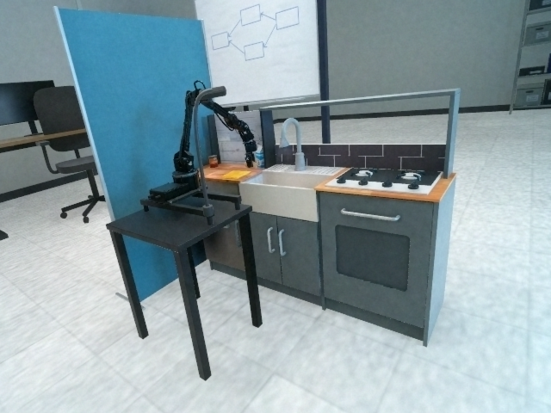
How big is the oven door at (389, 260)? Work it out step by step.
Physical size ≈ 35.1 cm
Edge pixels: (322, 255), (429, 263)
Apparent size = sqrt((429 - 322)^2 + (263 - 255)^2) = 107 px
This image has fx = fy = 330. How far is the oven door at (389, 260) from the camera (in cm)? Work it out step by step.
Depth = focal length * physical size / apparent size = 330 * 35.1 / 107 = 108.3 cm
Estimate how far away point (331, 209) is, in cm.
115.4
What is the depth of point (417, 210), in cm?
96.7
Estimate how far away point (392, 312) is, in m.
1.135
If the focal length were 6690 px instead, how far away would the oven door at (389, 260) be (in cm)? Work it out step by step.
Depth = focal length * physical size / apparent size = 6690 * 35.1 / 107 = 2194.6 cm
